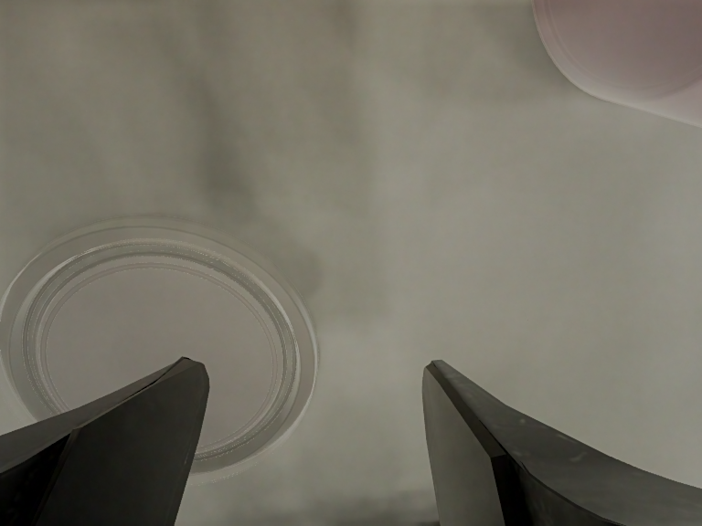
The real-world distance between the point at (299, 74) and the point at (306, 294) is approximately 7.5 centimeters.
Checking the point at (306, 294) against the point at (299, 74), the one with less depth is the point at (299, 74).
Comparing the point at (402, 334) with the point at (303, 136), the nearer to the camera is the point at (303, 136).
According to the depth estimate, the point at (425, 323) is 18.7 centimeters from the camera.
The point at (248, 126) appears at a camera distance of 15.2 centimeters.
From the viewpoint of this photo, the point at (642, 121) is 16.4 centimeters away.
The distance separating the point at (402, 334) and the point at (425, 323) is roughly 1.0 centimeters.
